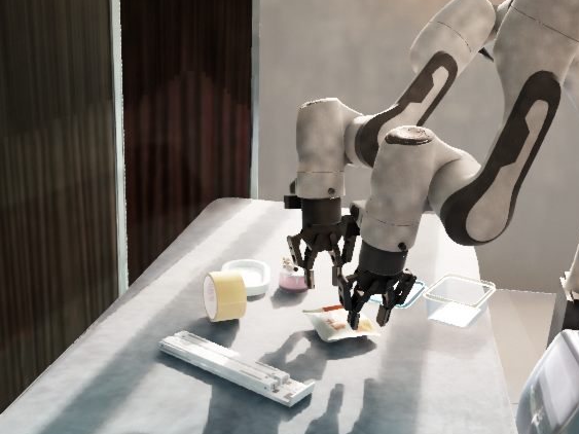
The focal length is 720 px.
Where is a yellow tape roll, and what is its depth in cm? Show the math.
Location: (231, 288)
Endpoints: (221, 271), (227, 319)
Span in the image = sqrt((227 - 221)**2 + (319 - 271)**2) = 48 px
Physical span ~ 8.7 cm
Distance = focal length * physical span / span in the image = 720 * 8.7 / 48 = 130.5 cm
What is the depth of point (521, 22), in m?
0.964
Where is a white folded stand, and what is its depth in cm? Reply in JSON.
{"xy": [211, 356], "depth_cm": 115.0}
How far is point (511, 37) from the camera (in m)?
0.976
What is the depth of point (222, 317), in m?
1.292
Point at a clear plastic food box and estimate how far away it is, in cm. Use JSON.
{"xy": [444, 300], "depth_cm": 134.1}
